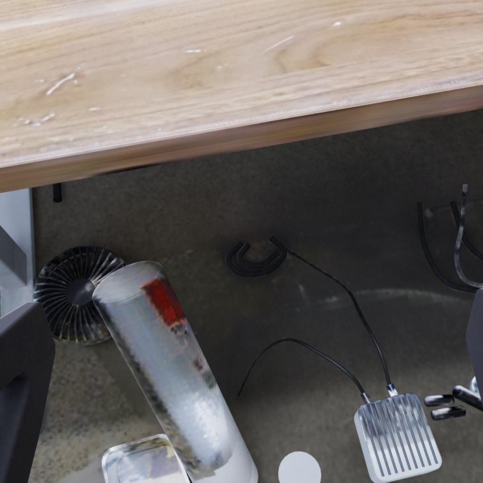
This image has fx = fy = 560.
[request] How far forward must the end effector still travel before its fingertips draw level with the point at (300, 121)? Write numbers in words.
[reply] two hundred eighteen millimetres
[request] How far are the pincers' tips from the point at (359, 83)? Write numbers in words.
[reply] two hundred forty-four millimetres
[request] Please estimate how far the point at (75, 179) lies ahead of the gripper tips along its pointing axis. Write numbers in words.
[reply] two hundred seven millimetres
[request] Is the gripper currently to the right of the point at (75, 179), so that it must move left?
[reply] yes
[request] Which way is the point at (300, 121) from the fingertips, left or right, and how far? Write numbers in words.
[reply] right twenty-nine millimetres
